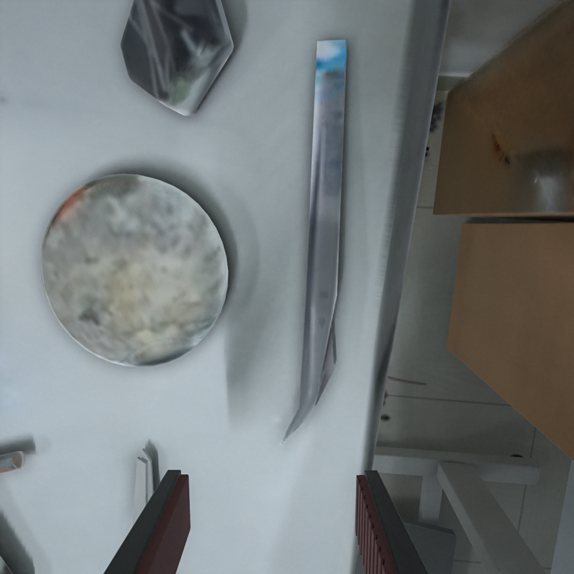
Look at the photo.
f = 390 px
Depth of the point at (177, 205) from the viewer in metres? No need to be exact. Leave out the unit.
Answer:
0.15
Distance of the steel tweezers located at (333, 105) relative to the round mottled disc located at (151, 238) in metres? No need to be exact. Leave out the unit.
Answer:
0.09
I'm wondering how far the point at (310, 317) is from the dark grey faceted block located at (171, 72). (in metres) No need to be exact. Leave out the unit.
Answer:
0.10
